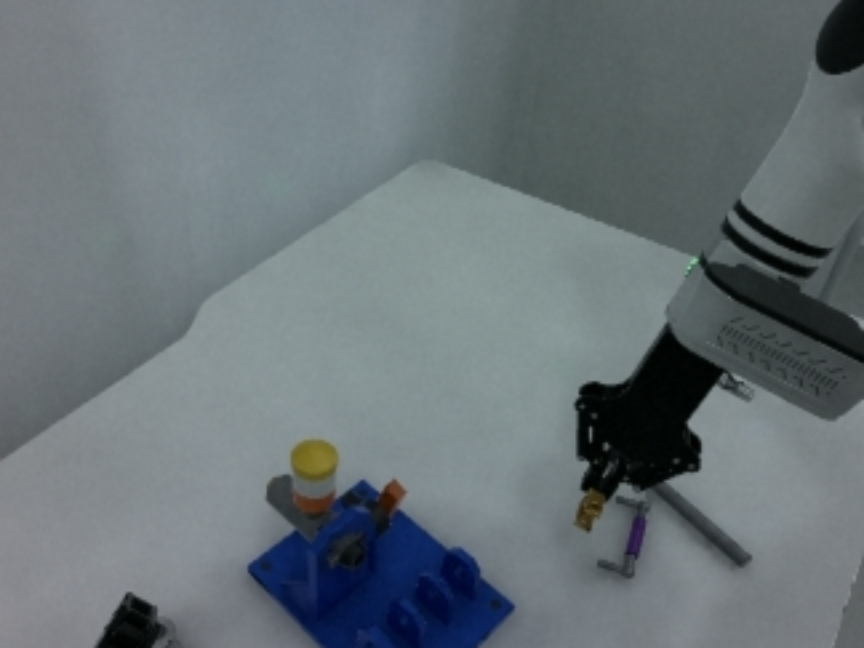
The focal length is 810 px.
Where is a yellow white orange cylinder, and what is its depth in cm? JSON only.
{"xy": [310, 478], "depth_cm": 48.9}
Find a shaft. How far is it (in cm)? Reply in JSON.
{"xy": [716, 534], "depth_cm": 60.2}
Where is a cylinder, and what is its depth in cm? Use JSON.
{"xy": [276, 500], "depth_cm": 53.9}
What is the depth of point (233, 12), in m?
0.707
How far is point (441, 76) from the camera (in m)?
1.036
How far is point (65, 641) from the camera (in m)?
0.539
